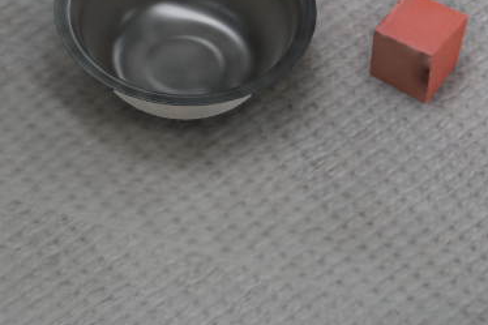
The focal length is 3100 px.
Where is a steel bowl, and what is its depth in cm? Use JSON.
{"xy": [209, 43], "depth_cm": 163.5}
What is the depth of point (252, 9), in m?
1.640
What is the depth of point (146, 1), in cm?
164.1
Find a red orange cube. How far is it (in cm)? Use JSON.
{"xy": [407, 31], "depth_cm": 161.6}
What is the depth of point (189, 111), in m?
1.576
